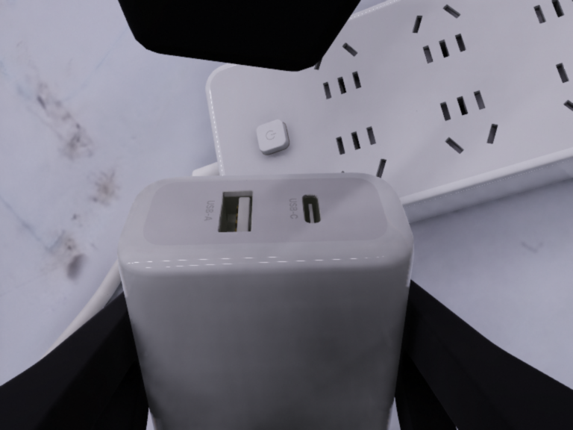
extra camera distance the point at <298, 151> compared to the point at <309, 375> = 5 inches
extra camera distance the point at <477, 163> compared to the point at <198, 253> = 5 inches
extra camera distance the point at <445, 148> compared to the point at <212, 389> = 5 inches
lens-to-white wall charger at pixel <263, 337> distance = 4 inches
